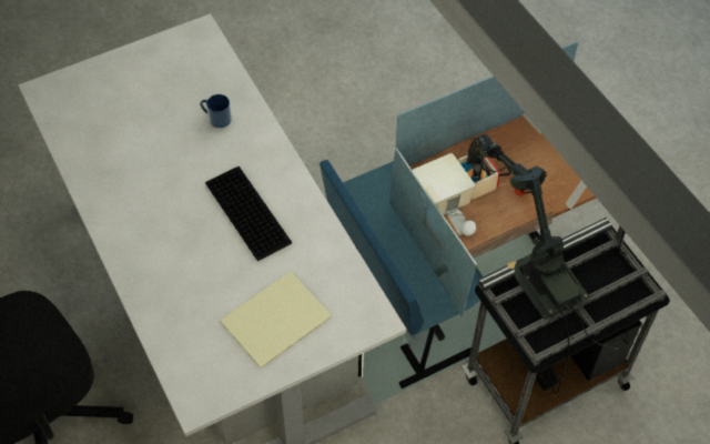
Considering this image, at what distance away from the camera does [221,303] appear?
3.671m

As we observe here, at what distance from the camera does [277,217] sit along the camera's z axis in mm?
3852

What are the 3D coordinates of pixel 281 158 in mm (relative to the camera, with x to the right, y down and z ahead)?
(-252, -218, 3984)

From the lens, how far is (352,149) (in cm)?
490.5

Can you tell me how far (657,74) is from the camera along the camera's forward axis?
5144 millimetres

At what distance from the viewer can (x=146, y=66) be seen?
4205 mm

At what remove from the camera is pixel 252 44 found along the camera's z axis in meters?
5.220

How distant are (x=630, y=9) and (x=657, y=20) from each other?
0.132 metres

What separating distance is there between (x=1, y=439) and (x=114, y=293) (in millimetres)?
953

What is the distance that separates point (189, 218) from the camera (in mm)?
3847

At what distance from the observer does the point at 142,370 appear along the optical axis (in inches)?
170.70

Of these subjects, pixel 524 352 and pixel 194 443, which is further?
pixel 194 443

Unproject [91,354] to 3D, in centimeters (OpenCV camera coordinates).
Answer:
(-98.8, 49.7, 436.9)

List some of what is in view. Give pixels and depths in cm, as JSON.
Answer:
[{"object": "keyboard", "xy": [232, 195], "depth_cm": 387.6}, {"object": "mug", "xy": [222, 106], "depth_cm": 406.3}]

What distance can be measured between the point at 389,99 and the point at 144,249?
5.399 ft

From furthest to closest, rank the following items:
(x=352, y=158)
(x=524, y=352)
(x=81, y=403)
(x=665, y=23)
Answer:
(x=665, y=23), (x=352, y=158), (x=81, y=403), (x=524, y=352)

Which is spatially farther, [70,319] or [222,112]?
[70,319]

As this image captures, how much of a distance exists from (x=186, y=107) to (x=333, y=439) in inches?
50.99
